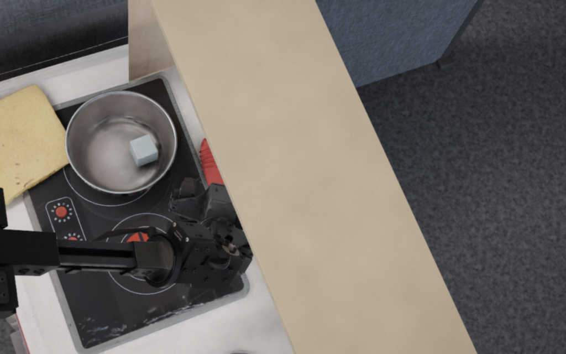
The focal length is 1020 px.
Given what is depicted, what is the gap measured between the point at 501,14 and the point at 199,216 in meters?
1.16

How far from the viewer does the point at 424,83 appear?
194.7 cm

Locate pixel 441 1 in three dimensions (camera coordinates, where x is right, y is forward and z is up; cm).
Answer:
(26.2, 168.0, 29.0)

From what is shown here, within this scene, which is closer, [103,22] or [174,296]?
[174,296]

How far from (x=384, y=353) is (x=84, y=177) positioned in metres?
0.54

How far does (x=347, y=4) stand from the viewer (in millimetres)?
1539

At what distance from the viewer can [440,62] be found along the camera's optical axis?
76.69 inches

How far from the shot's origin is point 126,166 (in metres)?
1.13

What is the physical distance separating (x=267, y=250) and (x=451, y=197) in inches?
49.03

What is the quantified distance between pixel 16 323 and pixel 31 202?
7.27 inches

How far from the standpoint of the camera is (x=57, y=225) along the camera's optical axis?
1.09 m

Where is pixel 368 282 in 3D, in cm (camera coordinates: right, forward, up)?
(5.7, 67.6, -7.0)

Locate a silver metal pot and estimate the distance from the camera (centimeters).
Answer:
[86,136], 113.0 centimeters

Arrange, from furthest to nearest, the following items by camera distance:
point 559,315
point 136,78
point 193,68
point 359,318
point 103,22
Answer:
point 559,315
point 103,22
point 136,78
point 193,68
point 359,318

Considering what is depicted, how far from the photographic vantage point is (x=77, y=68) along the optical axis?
3.819 ft

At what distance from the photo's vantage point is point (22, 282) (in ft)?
3.52

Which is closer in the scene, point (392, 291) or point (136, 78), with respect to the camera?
point (392, 291)

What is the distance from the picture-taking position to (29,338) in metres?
1.06

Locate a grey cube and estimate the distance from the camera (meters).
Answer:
(141,150), 1.109 meters
